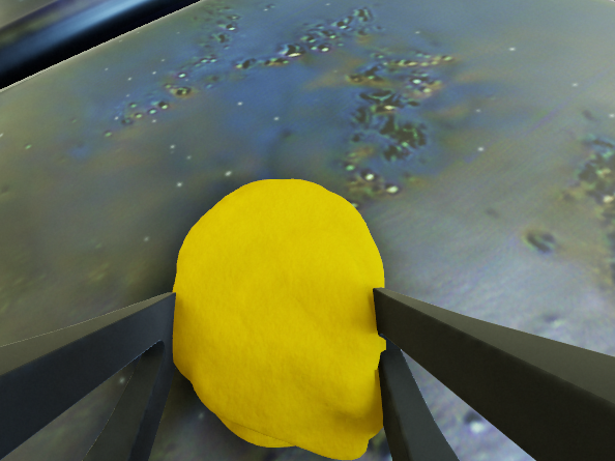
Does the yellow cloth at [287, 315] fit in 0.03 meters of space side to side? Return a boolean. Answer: False
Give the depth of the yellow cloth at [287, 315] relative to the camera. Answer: The yellow cloth at [287, 315] sits about 7.1 centimeters away.
